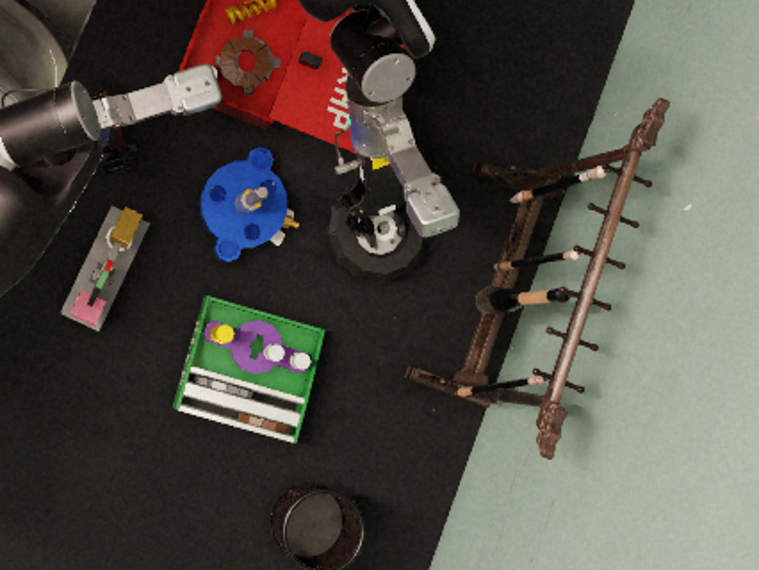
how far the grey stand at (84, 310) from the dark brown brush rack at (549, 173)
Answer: about 0.5m
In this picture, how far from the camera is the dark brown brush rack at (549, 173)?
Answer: about 1.5m
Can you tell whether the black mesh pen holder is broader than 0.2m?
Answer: no
